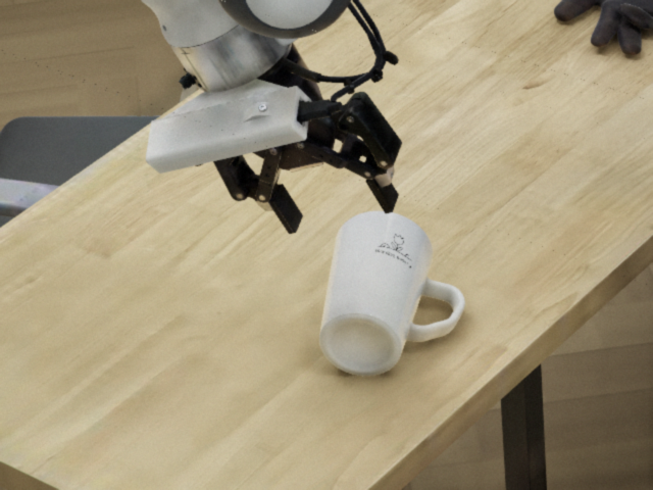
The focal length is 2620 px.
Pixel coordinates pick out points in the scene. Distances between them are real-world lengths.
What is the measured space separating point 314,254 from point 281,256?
0.098 ft

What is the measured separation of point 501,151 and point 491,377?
1.126 ft

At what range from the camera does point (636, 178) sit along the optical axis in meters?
2.37

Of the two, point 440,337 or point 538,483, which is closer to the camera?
point 440,337

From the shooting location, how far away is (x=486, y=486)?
10.134 feet

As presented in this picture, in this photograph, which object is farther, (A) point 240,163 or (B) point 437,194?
(B) point 437,194

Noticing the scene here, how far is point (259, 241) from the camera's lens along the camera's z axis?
7.679 feet

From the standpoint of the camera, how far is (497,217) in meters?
2.34

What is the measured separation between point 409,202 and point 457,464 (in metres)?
0.82

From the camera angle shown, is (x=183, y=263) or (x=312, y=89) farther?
(x=183, y=263)

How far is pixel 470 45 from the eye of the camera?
102.13 inches

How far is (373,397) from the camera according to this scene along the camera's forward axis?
7.018ft

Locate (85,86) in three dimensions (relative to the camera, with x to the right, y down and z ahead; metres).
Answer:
(-0.363, -0.239, 3.940)

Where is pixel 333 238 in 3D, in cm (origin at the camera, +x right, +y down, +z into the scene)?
(0.6, -0.6, 233.5)

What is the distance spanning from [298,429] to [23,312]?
30.6cm

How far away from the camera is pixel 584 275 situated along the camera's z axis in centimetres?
225.6

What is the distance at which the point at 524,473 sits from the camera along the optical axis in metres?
2.54
